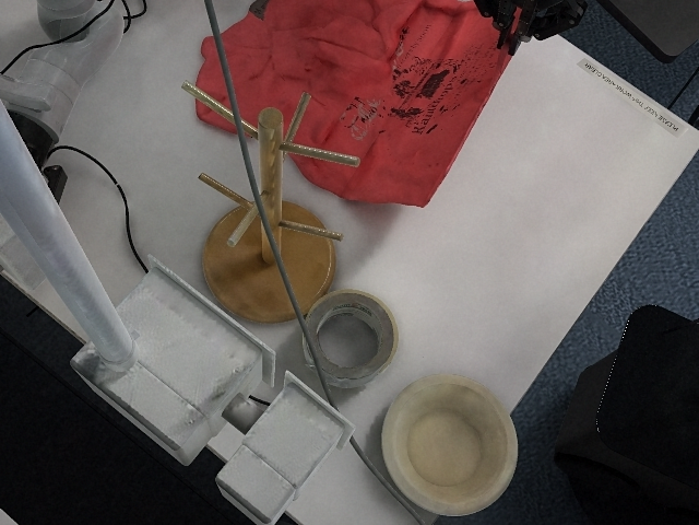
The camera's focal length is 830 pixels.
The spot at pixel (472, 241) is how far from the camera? 109.3 cm
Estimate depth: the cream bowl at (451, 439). 99.8 cm
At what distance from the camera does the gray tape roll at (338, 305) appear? 97.0 cm
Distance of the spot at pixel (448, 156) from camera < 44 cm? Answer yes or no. no
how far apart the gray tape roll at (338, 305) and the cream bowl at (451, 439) 21.2 cm
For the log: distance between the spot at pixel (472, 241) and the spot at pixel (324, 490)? 37.0 cm
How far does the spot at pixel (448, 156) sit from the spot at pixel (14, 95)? 52.3 cm
